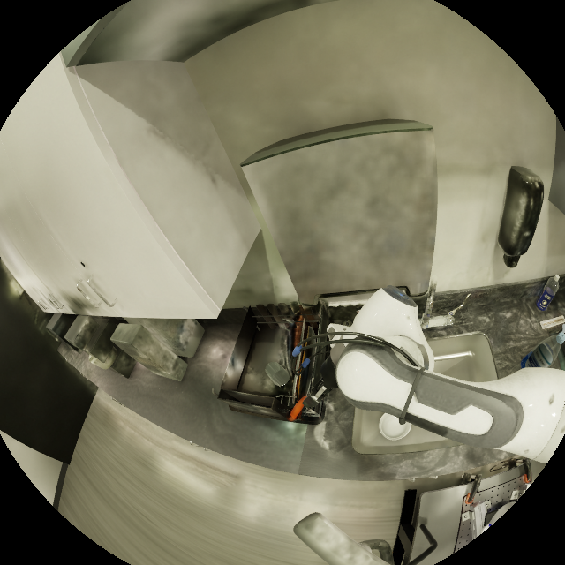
**In this image, which is closer: the rectangular box at (172, 340) or the faucet spout at (432, 287)?
(A) the faucet spout (B) the rectangular box**
A

**What's the distance to the drinking glass at (280, 375) from the camera position?
(A) 0.220 m (B) 0.481 m (C) 0.325 m (D) 0.711 m**
D

**What's the camera's distance to the surface at (328, 222)?
(A) 0.189 m (B) 0.093 m (C) 0.384 m**
C

